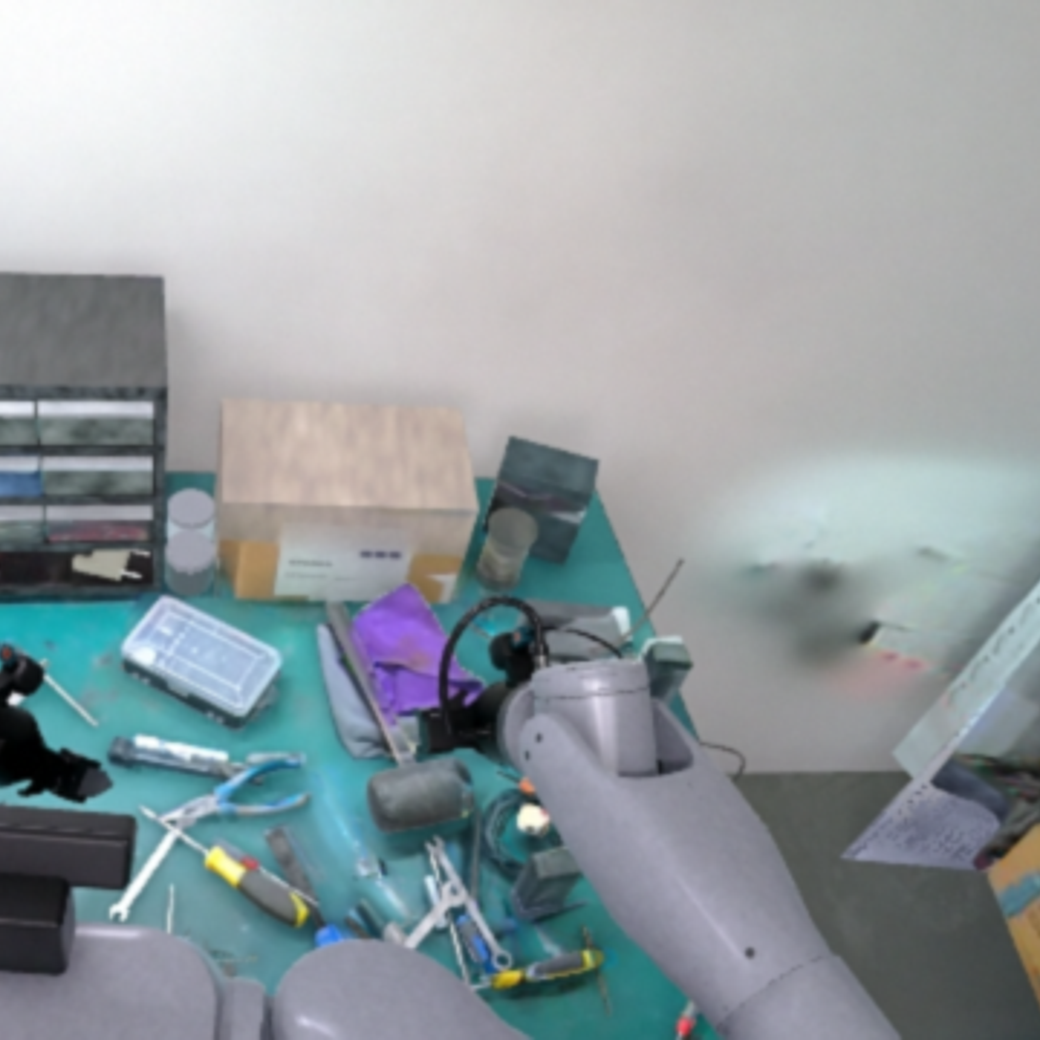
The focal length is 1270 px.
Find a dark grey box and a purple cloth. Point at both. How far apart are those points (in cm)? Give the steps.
Dark grey box: at (570, 478), depth ≈ 149.7 cm
Purple cloth: at (397, 619), depth ≈ 144.8 cm
Gap across the image ≈ 26.4 cm
Depth gap = 149.7 - 144.8 = 4.9 cm
Distance = √(gap across the image² + depth gap²) = √(26.4² + 4.9²) = 26.9 cm
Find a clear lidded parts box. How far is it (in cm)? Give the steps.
Location: (192, 657)
Edges: (136, 627), (275, 701)
Size in pixels = √((275 - 136)² + (701 - 627)²) = 157 px
Physical size ≈ 17.2 cm
Distance = focal length × physical size / size in pixels = 1270 × 17.2 / 157 = 139.1 cm
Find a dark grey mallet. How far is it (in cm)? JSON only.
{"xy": [446, 787], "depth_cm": 128.8}
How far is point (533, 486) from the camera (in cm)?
150.0
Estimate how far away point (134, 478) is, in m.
1.33
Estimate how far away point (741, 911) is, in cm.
72.6
